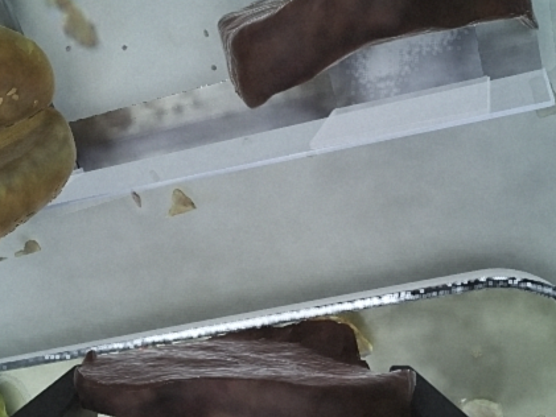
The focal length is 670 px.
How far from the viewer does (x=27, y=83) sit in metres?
0.174

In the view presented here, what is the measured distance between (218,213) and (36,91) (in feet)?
0.231

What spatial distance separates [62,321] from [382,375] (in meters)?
0.175

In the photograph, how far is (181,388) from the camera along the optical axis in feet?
0.388

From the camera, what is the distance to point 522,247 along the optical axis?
0.198m

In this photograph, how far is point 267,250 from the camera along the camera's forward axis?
223 millimetres

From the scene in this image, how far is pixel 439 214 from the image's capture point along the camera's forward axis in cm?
20.1

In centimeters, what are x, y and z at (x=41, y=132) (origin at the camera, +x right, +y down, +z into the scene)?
(-6.5, -2.1, 18.4)

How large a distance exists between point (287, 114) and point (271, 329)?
0.217ft

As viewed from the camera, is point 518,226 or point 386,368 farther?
point 386,368

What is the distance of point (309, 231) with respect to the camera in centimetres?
21.5

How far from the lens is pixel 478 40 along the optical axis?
0.177 m

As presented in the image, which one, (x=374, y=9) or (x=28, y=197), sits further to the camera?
(x=28, y=197)

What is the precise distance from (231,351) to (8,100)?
8.7cm

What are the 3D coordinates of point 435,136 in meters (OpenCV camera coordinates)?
(0.044, -0.020, 0.192)

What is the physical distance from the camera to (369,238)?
211 millimetres

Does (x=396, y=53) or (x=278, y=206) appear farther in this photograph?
(x=278, y=206)
